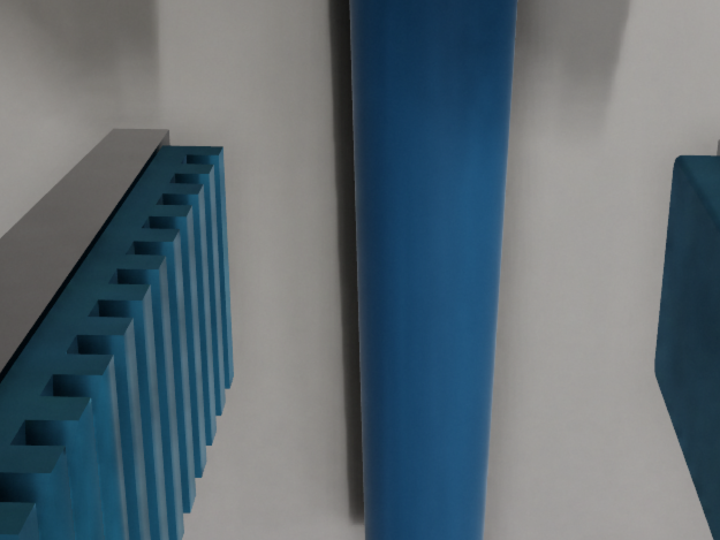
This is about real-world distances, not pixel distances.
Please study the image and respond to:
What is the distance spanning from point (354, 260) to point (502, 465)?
0.031 metres

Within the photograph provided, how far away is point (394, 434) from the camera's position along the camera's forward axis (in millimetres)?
121

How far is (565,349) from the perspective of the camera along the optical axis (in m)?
0.130

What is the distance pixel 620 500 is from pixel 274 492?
0.122 feet

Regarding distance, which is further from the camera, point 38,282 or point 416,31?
point 416,31

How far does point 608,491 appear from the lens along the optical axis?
142mm

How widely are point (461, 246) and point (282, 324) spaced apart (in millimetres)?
28

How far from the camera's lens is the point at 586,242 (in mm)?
122

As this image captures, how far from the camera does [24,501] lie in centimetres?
4.7

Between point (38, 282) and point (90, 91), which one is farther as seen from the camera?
point (90, 91)

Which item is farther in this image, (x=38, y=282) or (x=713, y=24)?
(x=713, y=24)

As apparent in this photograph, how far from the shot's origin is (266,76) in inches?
4.43

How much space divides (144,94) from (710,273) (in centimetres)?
5.7

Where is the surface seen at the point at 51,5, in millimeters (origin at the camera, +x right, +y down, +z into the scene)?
(-24, -21, 109)

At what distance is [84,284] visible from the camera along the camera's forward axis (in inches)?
2.50

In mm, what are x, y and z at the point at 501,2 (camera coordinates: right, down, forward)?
(10, -19, 95)

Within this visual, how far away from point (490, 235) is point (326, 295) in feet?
0.077

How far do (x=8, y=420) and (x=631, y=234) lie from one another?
8.0 cm

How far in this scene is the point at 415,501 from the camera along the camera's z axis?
0.411ft

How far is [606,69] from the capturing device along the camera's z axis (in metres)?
0.110

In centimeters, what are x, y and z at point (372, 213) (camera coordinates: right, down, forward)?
(0.1, -0.4, 10.7)
